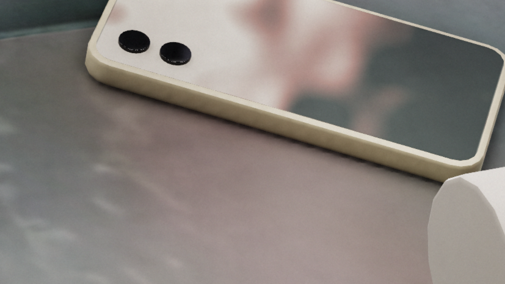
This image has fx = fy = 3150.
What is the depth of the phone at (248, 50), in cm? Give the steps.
True size ≈ 15.2 cm
Edge pixels: (104, 8), (495, 122)
Size in the image = √((495 - 104)² + (122 - 8)²) = 407 px
Depth = focal length × true size / size in the image = 3150 × 15.2 / 407 = 117.6 cm
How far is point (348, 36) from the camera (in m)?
1.189
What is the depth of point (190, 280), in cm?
109.2
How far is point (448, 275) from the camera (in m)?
0.686
